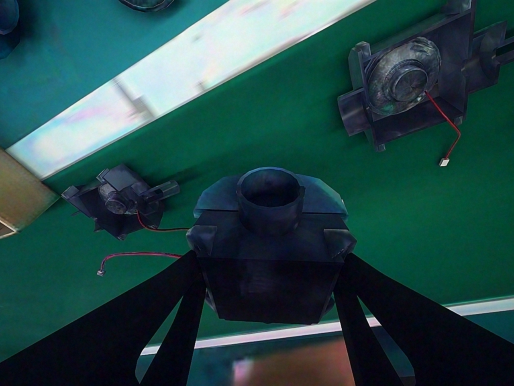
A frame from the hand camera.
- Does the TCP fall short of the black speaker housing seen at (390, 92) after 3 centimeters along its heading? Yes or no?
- Yes
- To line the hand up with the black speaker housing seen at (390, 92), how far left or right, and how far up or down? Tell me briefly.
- I'd say 7.9 centimeters to the right and 6.7 centimeters up.
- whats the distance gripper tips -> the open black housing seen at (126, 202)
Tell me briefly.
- It's 17.5 centimeters.
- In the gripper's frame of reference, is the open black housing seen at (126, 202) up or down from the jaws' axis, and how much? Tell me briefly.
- You'd move 3.5 centimeters down.
